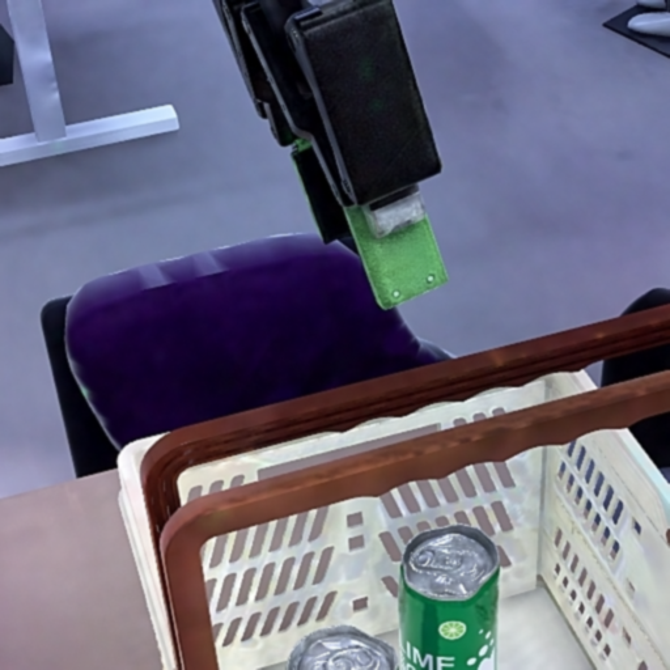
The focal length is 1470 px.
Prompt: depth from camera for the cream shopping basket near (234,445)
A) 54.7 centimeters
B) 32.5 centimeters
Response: A) 54.7 centimeters

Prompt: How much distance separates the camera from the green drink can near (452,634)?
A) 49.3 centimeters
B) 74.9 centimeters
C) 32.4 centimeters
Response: B) 74.9 centimeters

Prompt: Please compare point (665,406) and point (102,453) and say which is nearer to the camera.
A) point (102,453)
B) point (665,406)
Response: B) point (665,406)

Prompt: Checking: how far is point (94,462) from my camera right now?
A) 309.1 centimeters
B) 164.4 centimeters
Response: B) 164.4 centimeters

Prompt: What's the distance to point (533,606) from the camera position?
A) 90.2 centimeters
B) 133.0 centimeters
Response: A) 90.2 centimeters

